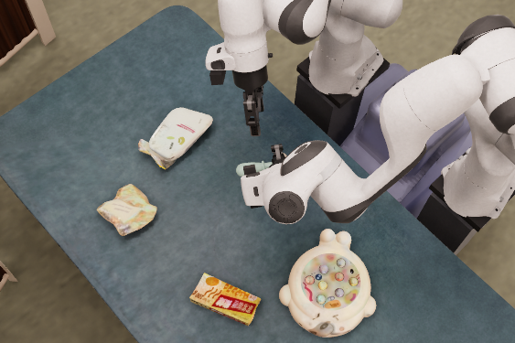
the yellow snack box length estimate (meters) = 0.15
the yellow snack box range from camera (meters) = 1.67
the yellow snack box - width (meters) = 0.07
